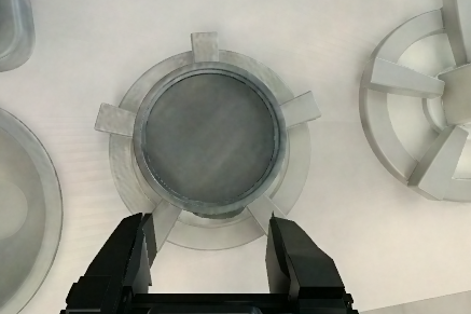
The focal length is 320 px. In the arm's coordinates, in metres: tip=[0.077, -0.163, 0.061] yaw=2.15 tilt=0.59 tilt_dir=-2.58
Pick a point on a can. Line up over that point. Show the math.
Can: at (185, 130)
Going straight down, the gripper lands at: (210, 212)
Error right in the picture ≈ -0.011 m
Error up in the picture ≈ 0.044 m
Picture right, in the arm's axes = (cos(yaw), sin(yaw)) = (cos(2.15), sin(2.15)) = (-0.547, 0.837)
Picture up, in the arm's axes = (-sin(yaw), cos(yaw)) = (-0.837, -0.547)
Move = error right · picture right + error up · picture up = -0.011 · (-0.547, 0.837) + 0.044 · (-0.837, -0.547) = (-0.031, -0.033) m
New position = tip + move = (0.077, -0.163) + (-0.031, -0.033) = (0.046, -0.196) m
Length of the move = √((-0.031)² + (-0.033)²) = 0.045 m
Lined up before moving (within 0.02 m)? 0.045 ≥ 0.02, so no
